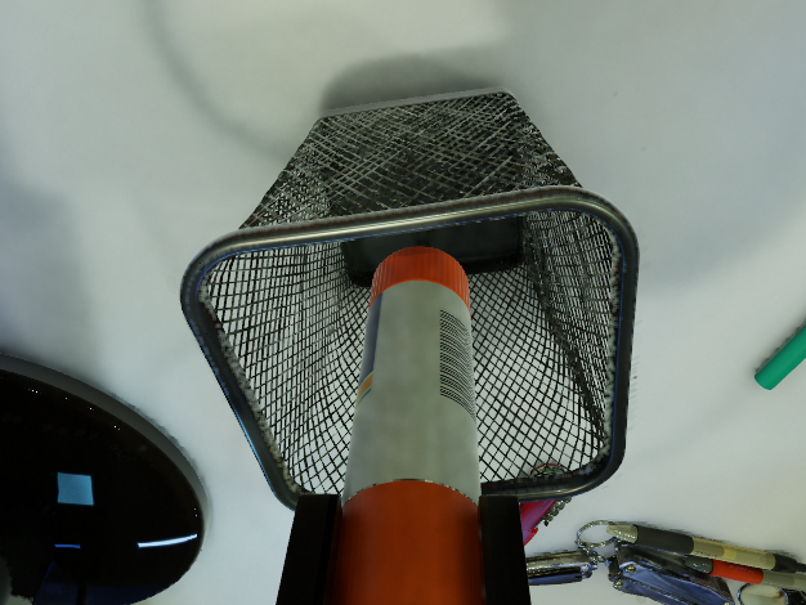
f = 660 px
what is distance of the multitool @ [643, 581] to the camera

about 39.9 centimetres

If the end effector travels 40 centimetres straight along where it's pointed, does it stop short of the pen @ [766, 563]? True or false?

false

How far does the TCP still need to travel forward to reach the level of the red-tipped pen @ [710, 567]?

about 15.3 centimetres

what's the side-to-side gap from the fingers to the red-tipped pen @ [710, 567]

right 17.6 centimetres

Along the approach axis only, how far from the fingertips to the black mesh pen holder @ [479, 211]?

about 4.4 centimetres

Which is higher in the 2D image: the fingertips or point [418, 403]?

point [418, 403]

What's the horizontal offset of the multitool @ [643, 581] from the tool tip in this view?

right 13.2 centimetres

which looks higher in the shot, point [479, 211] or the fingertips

point [479, 211]

